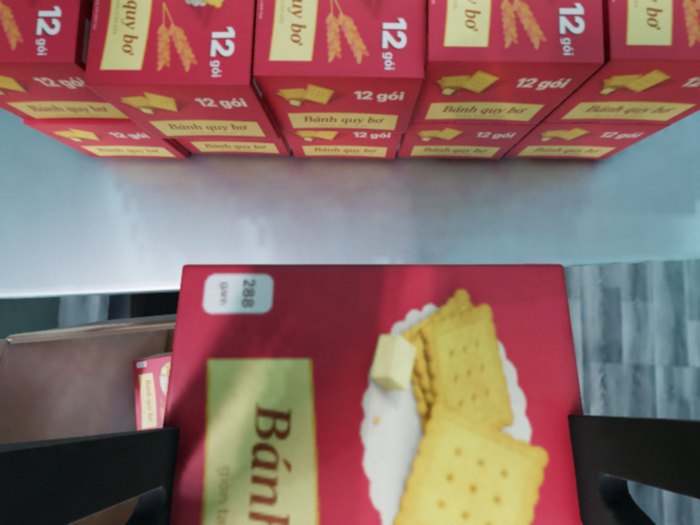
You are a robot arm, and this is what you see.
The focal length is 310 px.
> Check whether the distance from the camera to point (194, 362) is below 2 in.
No
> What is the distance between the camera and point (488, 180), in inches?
11.0 in
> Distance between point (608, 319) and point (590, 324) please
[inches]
2.6 in
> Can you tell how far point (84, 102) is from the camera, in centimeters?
20.7 cm
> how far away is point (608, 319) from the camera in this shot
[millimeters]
1066 mm
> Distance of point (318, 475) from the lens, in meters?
0.065 m
